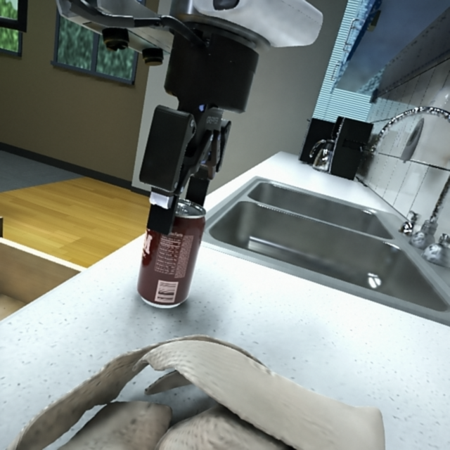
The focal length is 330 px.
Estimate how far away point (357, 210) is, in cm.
119.6
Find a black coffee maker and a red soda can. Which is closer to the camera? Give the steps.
Black coffee maker: pixel (354, 144), depth ≈ 203.2 cm
Red soda can: pixel (166, 286), depth ≈ 32.3 cm
Comparison: 32.3 < 203.2
Answer: red soda can
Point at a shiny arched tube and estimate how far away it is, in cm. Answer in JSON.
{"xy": [414, 111], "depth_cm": 82.6}
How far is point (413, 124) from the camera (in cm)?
145.4
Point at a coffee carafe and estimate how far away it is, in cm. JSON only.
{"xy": [328, 150], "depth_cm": 212.1}
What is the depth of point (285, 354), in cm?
31.6
